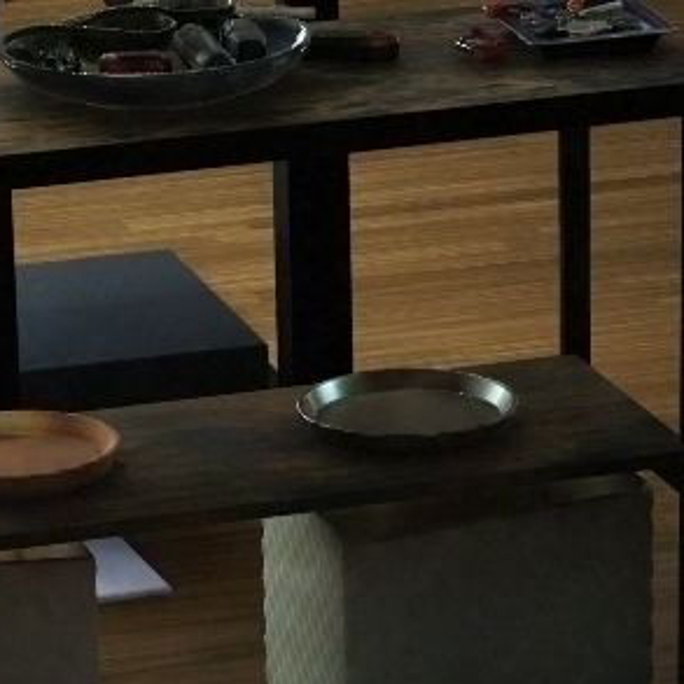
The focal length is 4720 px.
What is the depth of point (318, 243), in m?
5.191
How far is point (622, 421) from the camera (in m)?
4.359
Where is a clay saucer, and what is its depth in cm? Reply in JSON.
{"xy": [5, 440], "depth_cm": 435.1}
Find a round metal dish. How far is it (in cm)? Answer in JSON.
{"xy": [402, 400], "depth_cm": 441.9}
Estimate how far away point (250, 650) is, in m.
4.991
